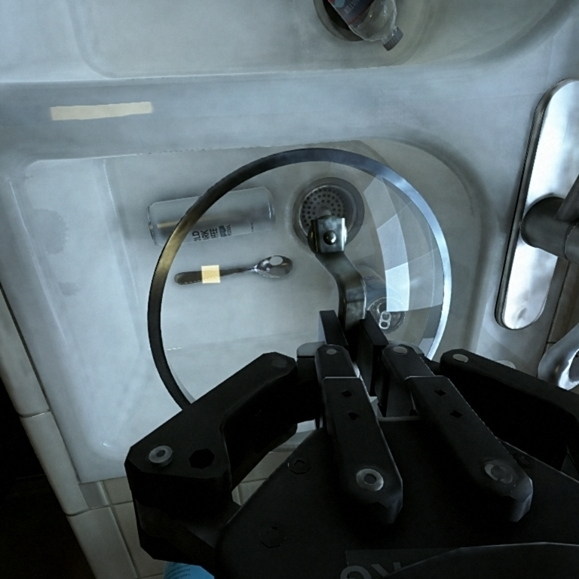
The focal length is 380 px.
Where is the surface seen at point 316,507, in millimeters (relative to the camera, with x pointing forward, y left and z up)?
(74, -5, -43)

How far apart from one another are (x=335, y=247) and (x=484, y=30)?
35.8 cm

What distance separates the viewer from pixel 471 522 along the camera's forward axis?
7.1 cm

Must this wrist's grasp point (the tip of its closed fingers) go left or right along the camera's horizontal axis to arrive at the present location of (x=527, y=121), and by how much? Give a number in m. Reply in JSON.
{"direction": "right", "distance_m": 0.187}

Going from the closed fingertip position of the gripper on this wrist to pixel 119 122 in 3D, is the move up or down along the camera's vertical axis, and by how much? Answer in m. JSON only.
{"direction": "up", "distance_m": 0.148}

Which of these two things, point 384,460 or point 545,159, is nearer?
point 384,460

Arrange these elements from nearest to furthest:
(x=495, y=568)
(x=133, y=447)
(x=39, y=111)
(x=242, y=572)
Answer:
1. (x=495, y=568)
2. (x=242, y=572)
3. (x=133, y=447)
4. (x=39, y=111)

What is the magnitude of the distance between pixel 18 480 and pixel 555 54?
2068mm

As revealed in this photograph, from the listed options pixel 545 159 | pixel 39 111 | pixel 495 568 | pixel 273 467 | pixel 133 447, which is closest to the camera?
pixel 495 568

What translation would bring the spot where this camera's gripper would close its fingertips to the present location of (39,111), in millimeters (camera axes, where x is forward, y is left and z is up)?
(105, 210, 150)

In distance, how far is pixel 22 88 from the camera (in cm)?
27.5

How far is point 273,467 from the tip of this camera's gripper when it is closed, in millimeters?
362

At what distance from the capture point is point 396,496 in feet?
0.226

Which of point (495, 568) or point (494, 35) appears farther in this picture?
point (494, 35)

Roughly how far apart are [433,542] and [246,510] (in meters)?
0.035

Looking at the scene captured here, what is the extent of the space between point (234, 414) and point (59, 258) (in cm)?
33.1

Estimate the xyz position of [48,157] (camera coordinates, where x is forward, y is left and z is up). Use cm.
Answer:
(29.7, 19.0, 10.4)

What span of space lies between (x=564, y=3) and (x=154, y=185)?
449mm

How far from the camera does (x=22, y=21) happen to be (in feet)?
1.102

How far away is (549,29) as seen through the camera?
30.7 centimetres

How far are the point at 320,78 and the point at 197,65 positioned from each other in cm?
26.2

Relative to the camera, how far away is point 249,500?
76 mm

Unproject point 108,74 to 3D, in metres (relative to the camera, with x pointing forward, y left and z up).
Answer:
(0.471, 0.226, 0.269)

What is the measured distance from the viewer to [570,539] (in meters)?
0.067

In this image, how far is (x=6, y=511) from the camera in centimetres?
145.2

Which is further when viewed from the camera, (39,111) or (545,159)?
(545,159)

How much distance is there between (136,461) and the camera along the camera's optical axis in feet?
0.267
